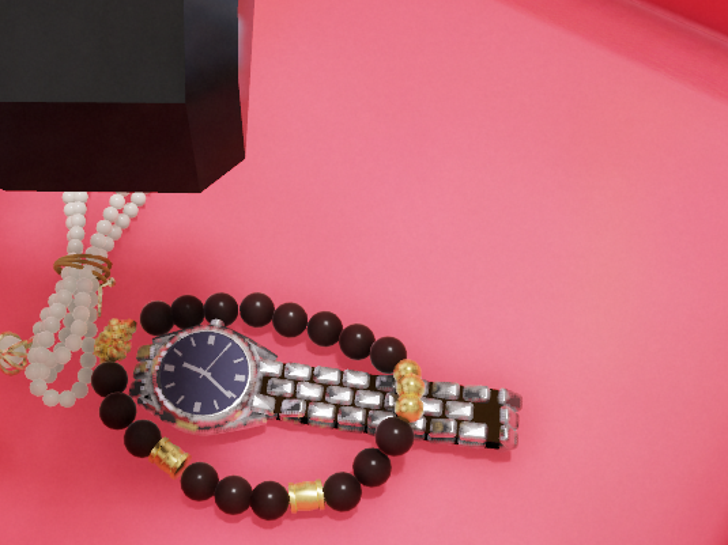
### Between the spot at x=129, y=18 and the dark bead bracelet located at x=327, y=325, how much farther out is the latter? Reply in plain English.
Around 0.112m deeper.

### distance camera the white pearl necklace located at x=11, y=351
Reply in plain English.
The camera is 0.210m from the white pearl necklace located at x=11, y=351.

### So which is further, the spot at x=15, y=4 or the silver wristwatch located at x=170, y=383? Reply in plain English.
the silver wristwatch located at x=170, y=383

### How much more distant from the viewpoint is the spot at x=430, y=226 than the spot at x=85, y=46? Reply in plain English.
The spot at x=430, y=226 is 0.134m farther back.

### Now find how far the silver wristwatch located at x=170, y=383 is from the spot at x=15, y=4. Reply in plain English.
roughly 0.118m

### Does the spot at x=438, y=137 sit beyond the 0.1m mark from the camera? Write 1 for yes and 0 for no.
1

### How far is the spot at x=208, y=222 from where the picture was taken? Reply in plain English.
The depth is 0.238m.

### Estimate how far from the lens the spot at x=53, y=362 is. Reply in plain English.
0.211m.

